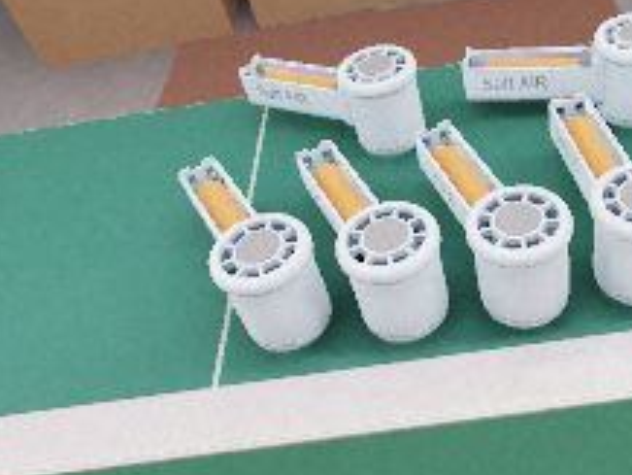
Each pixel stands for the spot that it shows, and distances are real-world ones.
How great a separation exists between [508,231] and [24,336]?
0.316 metres

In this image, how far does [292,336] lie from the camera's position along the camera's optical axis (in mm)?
408

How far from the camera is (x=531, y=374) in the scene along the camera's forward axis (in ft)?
1.187

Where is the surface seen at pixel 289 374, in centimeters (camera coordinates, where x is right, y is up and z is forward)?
(-0.9, -7.7, 41.0)

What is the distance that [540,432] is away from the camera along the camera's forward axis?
13.42 inches

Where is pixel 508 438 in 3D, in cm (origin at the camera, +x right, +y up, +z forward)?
(10.0, -10.1, 34.4)

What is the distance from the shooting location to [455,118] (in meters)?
0.536

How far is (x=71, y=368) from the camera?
459 millimetres

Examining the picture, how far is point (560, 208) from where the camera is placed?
0.353 meters

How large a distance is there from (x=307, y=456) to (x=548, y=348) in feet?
0.459

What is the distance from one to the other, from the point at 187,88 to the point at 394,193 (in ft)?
2.797

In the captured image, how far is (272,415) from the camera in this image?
0.392 m

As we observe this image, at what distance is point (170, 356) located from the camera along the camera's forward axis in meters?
0.444

